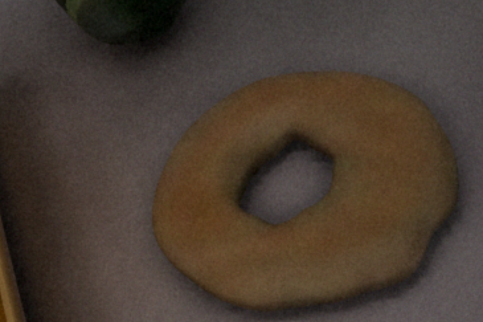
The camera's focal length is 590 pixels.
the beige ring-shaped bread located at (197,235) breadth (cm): 11.0
